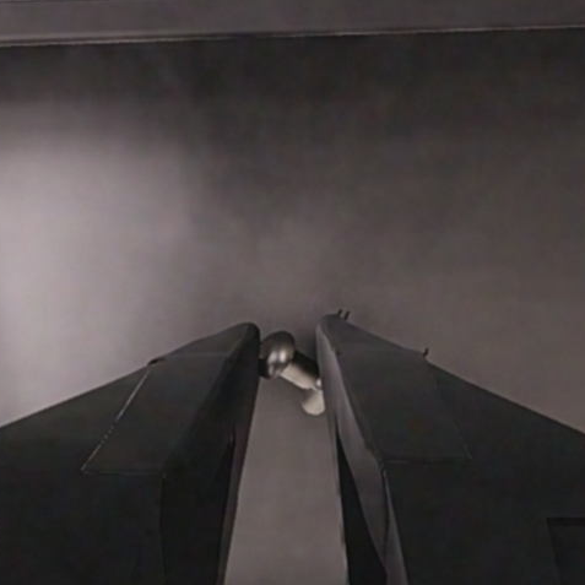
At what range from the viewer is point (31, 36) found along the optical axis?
13.9 centimetres

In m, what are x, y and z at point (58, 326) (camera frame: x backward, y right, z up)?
(-0.187, -0.044, -0.006)

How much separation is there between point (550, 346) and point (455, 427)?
0.098 meters

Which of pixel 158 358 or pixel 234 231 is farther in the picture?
pixel 234 231

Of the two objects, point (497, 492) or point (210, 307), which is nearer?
point (497, 492)

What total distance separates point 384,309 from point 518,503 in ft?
0.337

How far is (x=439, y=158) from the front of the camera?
174 mm

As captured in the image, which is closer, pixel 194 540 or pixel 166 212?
pixel 194 540

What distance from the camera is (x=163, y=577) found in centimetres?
9.4

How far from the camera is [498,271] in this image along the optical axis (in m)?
0.186

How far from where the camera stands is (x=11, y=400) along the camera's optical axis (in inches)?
7.67

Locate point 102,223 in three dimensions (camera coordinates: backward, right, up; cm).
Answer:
(-17.7, -3.4, 1.2)

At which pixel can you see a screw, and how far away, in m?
[270,361], 0.160 m

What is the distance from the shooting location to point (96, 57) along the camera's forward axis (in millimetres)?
162

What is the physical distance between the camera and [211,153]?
171 mm

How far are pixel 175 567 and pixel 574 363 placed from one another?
0.327ft

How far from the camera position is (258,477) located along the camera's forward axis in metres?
0.208

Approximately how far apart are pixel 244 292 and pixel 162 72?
4.4 cm
